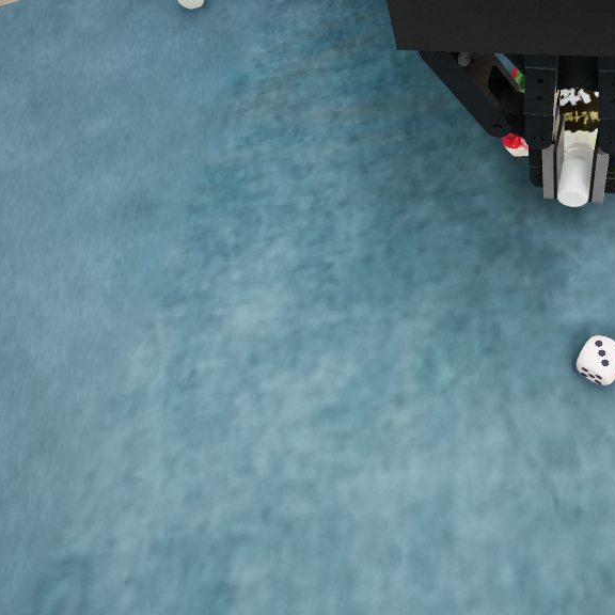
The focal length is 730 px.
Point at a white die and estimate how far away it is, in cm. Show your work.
Pixel: (608, 364)
Edge pixels: (589, 379), (612, 340)
Span in the image = sqrt((612 - 589)^2 + (379 - 340)^2) = 45 px
Actual span: about 2.2 cm
Depth = focal length * actual span / span in the image = 730 * 2.2 / 45 = 35.7 cm
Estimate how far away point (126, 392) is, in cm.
40.5
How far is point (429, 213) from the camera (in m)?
0.410
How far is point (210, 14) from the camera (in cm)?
52.8
